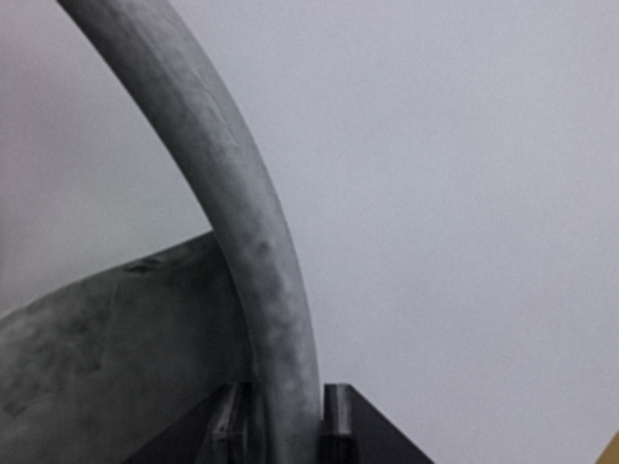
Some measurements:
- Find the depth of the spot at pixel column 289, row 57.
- From the viewpoint of this photo, the spot at pixel column 289, row 57 is 7.1 inches away.
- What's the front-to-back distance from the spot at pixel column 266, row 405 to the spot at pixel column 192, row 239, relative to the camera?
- From the viewpoint, the spot at pixel column 192, row 239 is farther than the spot at pixel column 266, row 405 by approximately 0.9 inches.
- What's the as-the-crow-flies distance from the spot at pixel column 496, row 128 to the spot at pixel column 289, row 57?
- In the real scene, the spot at pixel column 496, row 128 and the spot at pixel column 289, row 57 are separated by 3.5 inches, point to point.
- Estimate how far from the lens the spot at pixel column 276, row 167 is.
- The camera is separated from the spot at pixel column 276, row 167 by 7.3 inches.
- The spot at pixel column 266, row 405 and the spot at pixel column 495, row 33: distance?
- The distance from the spot at pixel column 266, row 405 to the spot at pixel column 495, row 33 is 6.7 inches.
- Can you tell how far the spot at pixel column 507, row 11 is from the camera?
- The spot at pixel column 507, row 11 is at a depth of 7.2 inches.
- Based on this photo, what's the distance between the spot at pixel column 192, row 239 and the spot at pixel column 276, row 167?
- The straight-line distance between the spot at pixel column 192, row 239 and the spot at pixel column 276, row 167 is 3.1 inches.
